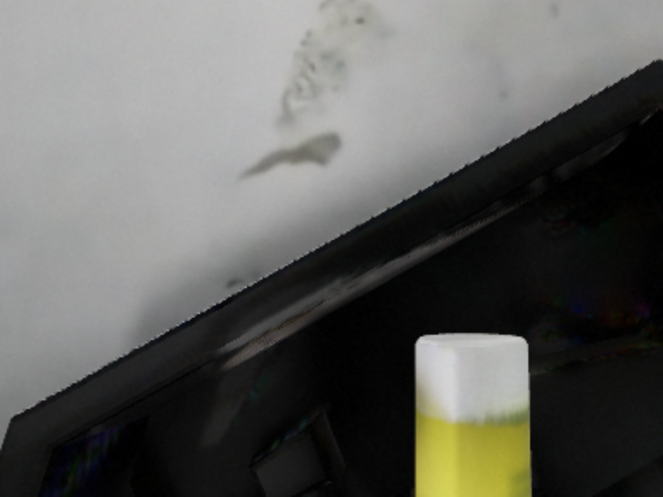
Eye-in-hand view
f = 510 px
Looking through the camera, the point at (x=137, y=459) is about 120 mm away.
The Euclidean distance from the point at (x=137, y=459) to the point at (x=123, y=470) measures 4 mm.
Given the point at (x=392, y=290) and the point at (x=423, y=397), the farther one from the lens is the point at (x=392, y=290).
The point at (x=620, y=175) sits 106 mm from the camera.
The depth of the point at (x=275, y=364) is 117 mm.
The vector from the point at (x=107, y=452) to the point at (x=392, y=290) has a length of 63 mm.
